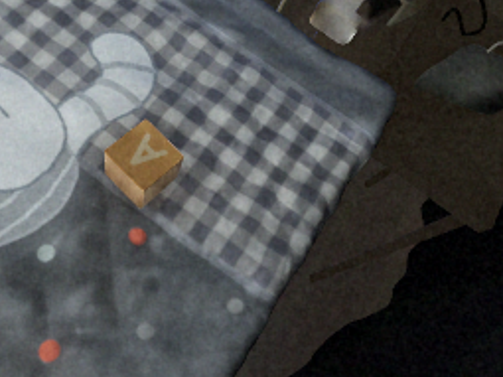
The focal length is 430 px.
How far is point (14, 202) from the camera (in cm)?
22.4
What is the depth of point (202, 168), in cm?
24.8
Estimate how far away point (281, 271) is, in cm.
23.7
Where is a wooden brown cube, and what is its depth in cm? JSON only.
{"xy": [141, 152], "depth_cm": 21.5}
